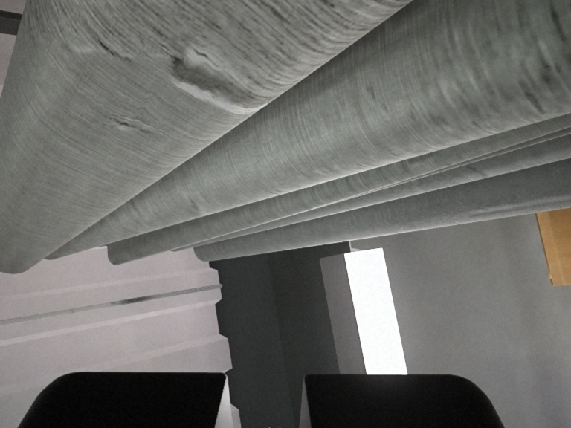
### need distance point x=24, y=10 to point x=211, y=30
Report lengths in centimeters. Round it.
15 centimeters.

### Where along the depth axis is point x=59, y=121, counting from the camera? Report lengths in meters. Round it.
0.29 meters.

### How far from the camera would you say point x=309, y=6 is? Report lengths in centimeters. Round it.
16 centimeters.

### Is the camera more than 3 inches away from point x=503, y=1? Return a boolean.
True

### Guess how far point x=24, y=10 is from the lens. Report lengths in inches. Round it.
10 inches.

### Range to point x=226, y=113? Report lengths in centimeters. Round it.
23 centimeters.

